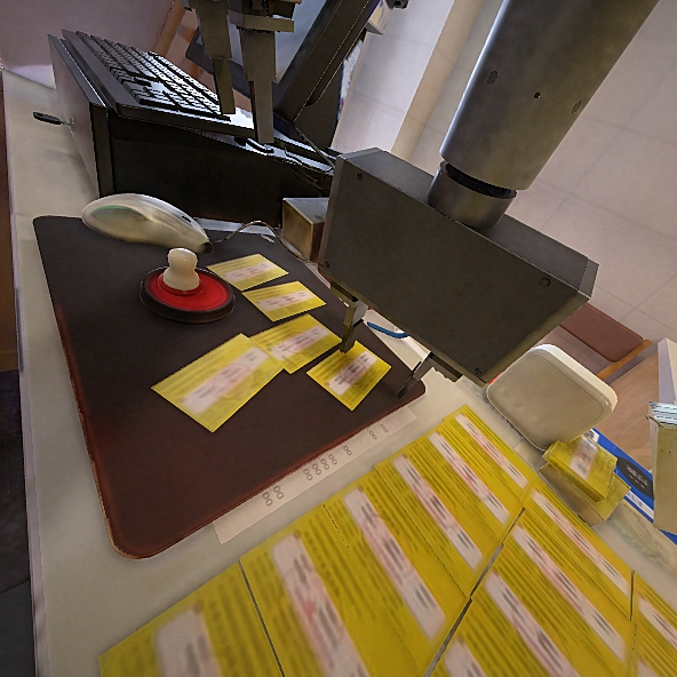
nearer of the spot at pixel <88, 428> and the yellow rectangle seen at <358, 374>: spot at pixel <88, 428>
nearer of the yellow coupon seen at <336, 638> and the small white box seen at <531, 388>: yellow coupon
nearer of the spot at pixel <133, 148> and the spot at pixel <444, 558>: spot at pixel <444, 558>
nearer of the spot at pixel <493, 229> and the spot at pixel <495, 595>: spot at pixel <493, 229>
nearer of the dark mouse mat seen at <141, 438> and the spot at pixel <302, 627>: spot at pixel <302, 627>
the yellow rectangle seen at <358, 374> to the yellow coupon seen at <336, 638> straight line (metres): 0.187
